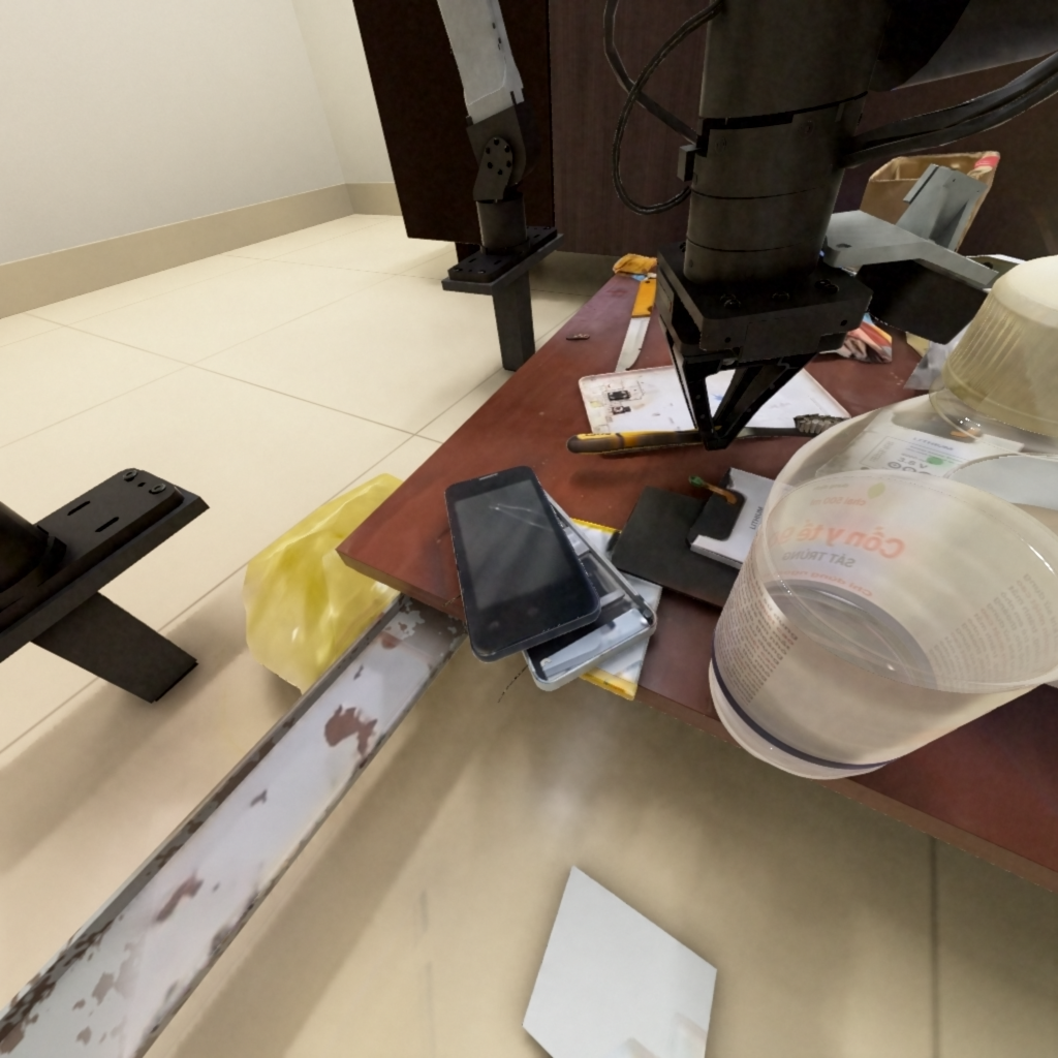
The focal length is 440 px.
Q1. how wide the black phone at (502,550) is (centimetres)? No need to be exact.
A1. I'd say 6 cm.

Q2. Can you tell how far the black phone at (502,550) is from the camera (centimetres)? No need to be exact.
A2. Maybe 23 cm.

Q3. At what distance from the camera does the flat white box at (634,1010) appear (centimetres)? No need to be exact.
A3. Around 21 cm.

